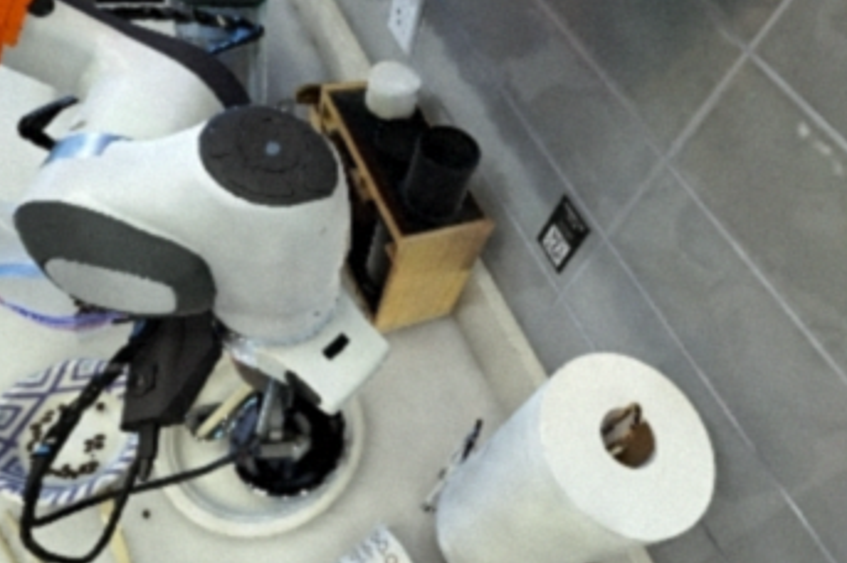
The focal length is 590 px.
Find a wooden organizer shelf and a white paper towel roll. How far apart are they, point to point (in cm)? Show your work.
Wooden organizer shelf: pixel (430, 282), depth ≈ 72.7 cm
White paper towel roll: pixel (571, 487), depth ≈ 38.5 cm
Gap across the image ≈ 16.0 cm
Depth gap = 72.7 - 38.5 = 34.2 cm
Distance = sqrt(gap across the image^2 + depth gap^2) = sqrt(16.0^2 + 34.2^2) = 37.8 cm
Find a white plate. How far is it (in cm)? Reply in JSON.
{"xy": [223, 514], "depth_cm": 59.9}
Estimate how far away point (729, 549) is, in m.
0.504
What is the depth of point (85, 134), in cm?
32.3
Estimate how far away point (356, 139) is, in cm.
70.4
